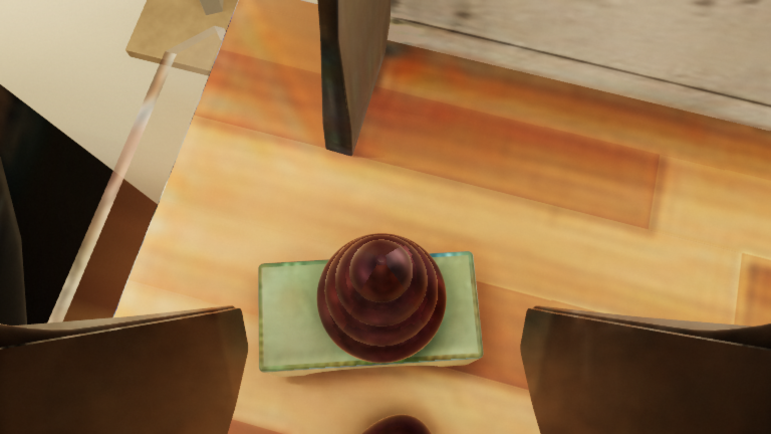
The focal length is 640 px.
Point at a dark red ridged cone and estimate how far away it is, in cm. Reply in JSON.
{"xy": [373, 297], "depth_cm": 13.4}
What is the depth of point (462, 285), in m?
0.178
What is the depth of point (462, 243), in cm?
21.1
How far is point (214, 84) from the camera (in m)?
0.227
